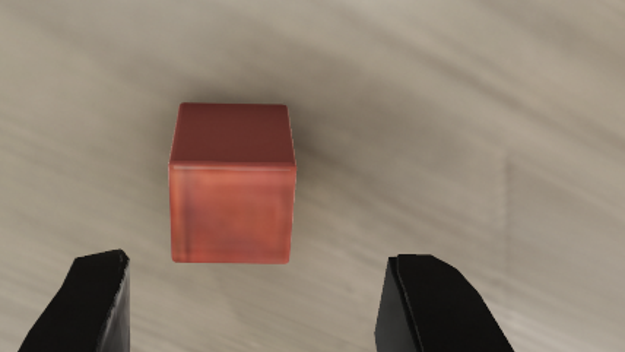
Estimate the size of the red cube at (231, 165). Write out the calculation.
Physical span ~ 4.0 cm
Endpoints: (230, 262), (233, 103)
Apparent span = sqrt((233 - 230)**2 + (262 - 103)**2) = 159 px
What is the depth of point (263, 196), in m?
0.146
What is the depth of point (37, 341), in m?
0.100
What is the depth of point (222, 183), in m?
0.144
